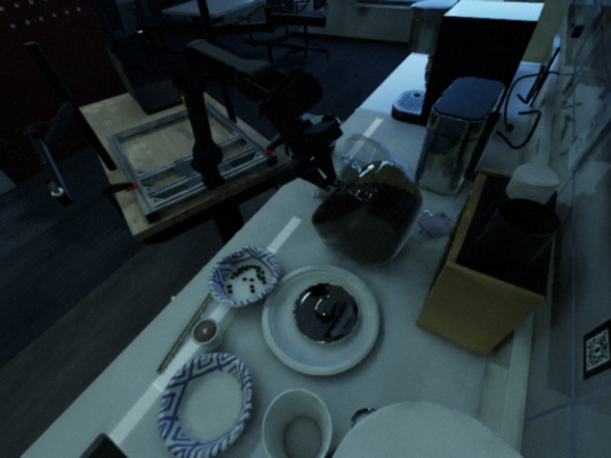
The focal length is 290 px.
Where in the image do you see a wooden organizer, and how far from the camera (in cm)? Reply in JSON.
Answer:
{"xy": [470, 318], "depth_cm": 45.7}

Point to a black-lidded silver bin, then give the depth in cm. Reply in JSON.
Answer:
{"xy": [471, 132], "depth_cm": 65.2}

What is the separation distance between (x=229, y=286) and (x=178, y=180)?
56.9 cm

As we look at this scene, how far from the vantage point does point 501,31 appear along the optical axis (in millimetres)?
767

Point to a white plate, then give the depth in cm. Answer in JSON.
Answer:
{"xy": [350, 351], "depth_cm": 52.3}

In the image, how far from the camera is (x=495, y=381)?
0.432 m

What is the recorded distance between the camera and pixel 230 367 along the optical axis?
50.7 centimetres

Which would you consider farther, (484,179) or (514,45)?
(514,45)

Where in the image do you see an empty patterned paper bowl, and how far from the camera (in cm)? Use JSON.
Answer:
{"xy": [222, 394], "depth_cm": 49.8}

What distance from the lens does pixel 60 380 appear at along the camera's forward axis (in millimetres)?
1368

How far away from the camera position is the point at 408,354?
20.58 inches

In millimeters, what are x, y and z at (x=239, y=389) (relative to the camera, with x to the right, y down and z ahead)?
(-114, 275, 499)

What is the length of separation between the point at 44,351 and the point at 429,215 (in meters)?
1.899

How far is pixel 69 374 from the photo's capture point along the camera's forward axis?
1383 millimetres

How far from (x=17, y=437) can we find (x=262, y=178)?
4.906ft

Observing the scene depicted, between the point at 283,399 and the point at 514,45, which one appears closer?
the point at 283,399

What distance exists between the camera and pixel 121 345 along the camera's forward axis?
1.461 meters

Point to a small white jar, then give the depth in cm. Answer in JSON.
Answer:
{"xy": [534, 186], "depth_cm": 45.6}

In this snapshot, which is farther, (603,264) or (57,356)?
(57,356)

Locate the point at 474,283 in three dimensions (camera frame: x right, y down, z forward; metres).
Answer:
(0.234, 0.076, 0.405)

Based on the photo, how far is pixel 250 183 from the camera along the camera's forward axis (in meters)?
1.069

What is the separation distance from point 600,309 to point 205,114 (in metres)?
0.853

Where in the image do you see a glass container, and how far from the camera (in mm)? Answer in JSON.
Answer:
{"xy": [360, 203], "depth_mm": 532}
